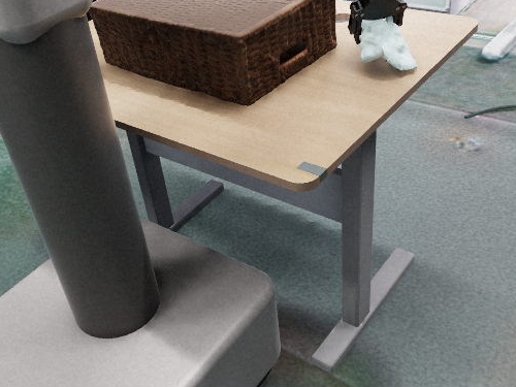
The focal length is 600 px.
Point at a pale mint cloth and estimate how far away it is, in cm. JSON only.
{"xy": [385, 31], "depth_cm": 101.1}
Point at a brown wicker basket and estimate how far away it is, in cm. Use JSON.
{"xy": [238, 21], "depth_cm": 97.0}
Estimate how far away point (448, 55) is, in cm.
104.9
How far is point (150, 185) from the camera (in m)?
1.56
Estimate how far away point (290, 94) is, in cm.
100.9
